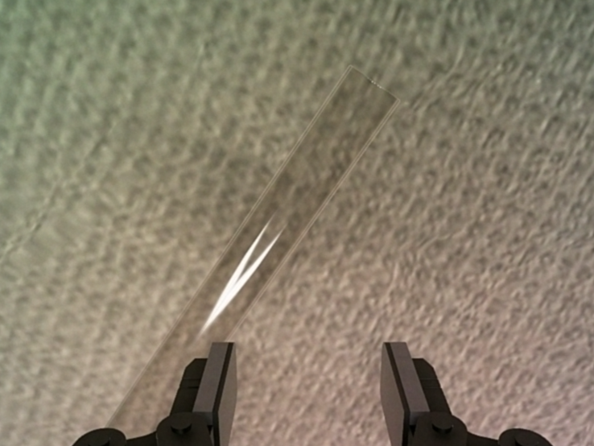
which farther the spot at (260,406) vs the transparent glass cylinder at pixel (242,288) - the spot at (260,406)
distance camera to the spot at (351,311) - 0.230 m
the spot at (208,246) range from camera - 0.220 m
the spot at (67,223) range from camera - 0.217 m
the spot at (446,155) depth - 0.211 m
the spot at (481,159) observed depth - 0.212 m
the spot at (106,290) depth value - 0.225 m
